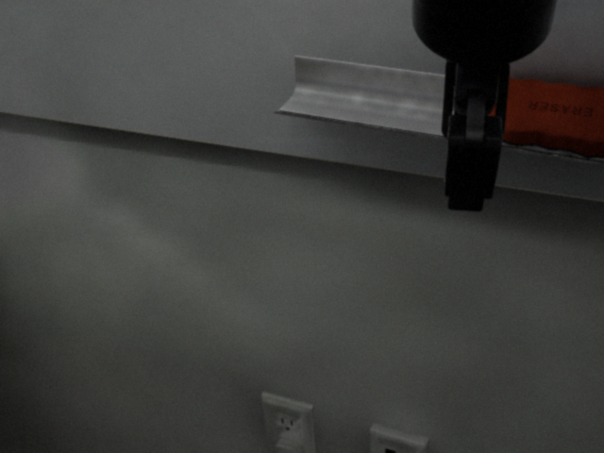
<question>For this image, determine the depth of the whiteboard tray at (380, 92). [inches]</question>
<answer>27</answer>
<question>From the camera's viewpoint, is point (110, 288) closer in than point (287, 197)?</question>
<answer>no</answer>
<question>How far is point (218, 331) from where the picture was taken in inches?</question>
<answer>39</answer>
